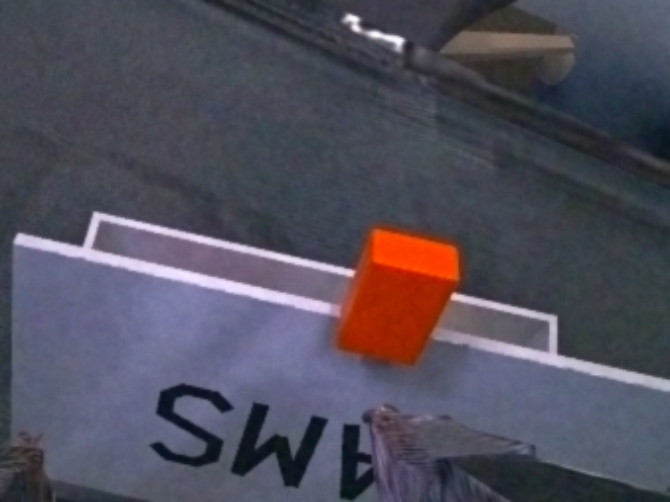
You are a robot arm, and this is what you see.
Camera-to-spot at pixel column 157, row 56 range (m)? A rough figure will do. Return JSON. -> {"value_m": 0.39}
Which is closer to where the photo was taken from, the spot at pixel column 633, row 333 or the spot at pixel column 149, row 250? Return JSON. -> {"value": "spot at pixel column 149, row 250"}
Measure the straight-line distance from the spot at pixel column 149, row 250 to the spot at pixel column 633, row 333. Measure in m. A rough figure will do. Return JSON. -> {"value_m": 0.19}
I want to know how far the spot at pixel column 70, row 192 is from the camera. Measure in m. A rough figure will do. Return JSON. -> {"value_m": 0.34}
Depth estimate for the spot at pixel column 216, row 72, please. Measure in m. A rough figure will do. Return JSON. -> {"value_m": 0.39}
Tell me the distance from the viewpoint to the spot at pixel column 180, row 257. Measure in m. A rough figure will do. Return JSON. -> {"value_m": 0.31}
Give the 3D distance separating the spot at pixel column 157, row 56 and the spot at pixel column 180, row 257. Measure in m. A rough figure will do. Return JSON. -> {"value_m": 0.12}
